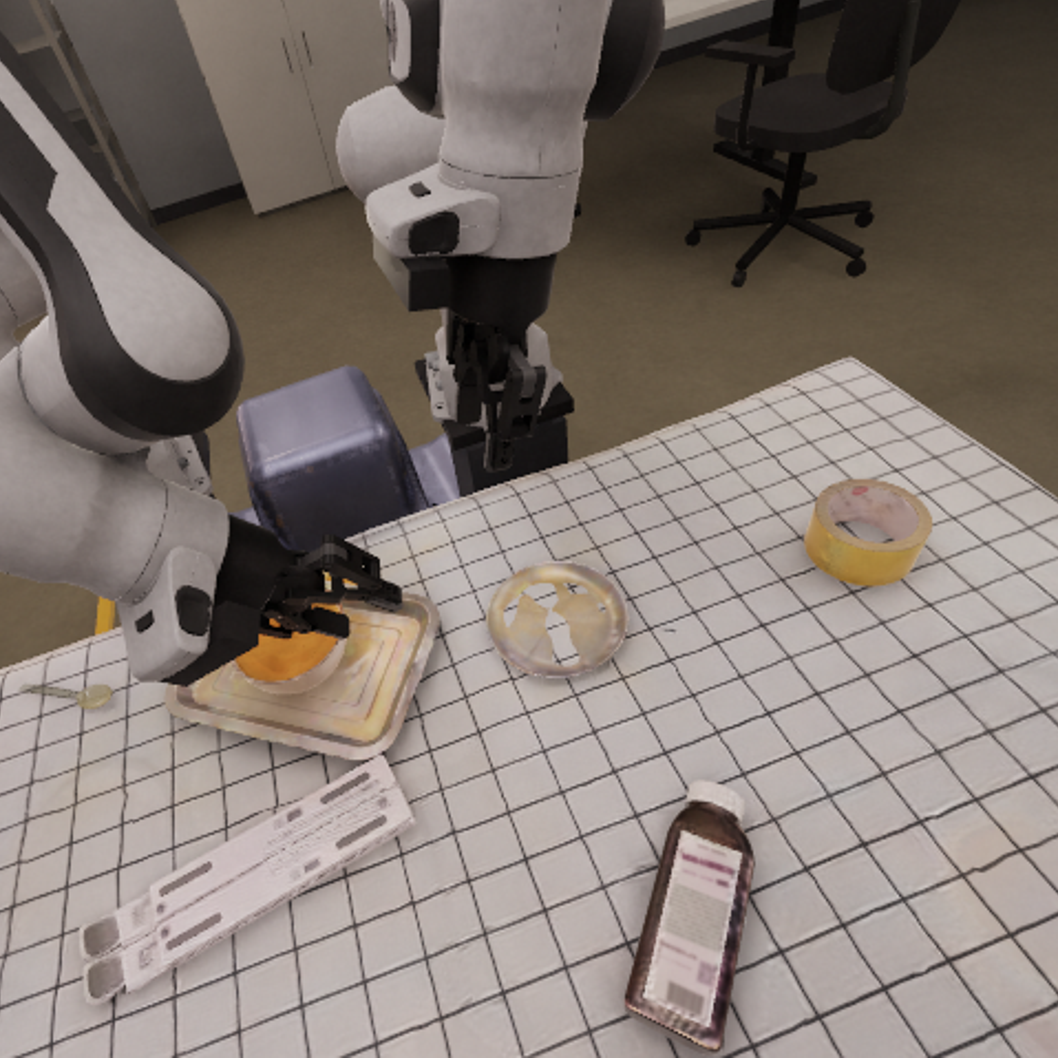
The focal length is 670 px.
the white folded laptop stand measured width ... 7 centimeters
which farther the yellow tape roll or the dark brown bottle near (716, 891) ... the yellow tape roll
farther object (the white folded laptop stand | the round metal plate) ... the round metal plate
